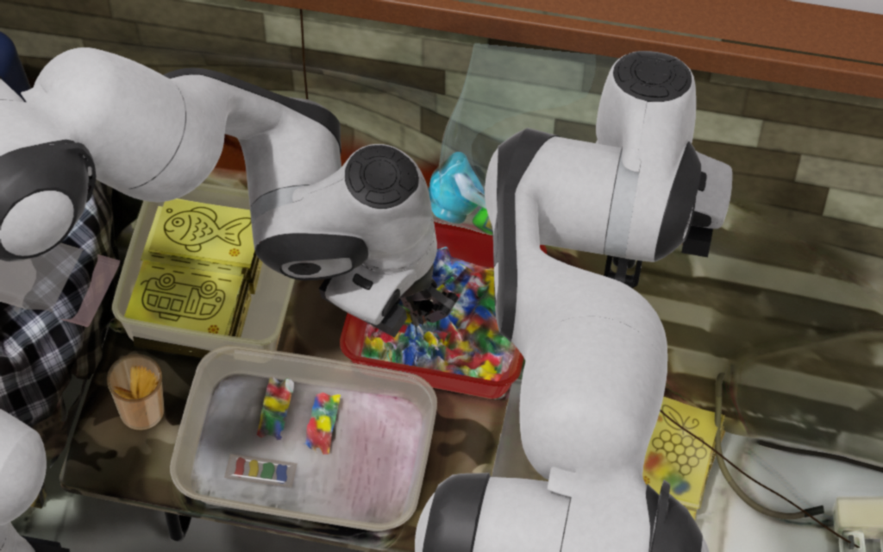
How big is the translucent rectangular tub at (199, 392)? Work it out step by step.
Actual size ~ 27.4 cm
Opposite edges: (182, 417), (427, 457)
Size in the image = sqrt((427 - 182)**2 + (457 - 417)**2) = 248 px
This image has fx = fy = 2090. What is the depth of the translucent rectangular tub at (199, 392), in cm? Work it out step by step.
Depth = focal length * actual size / size in the image = 2090 * 27.4 / 248 = 230.9 cm
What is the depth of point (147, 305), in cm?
237.4
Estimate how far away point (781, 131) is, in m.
2.176
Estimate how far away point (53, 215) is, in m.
1.719
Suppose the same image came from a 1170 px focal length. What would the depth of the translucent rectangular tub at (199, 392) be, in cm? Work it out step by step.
Depth = focal length * actual size / size in the image = 1170 * 27.4 / 248 = 129.3 cm
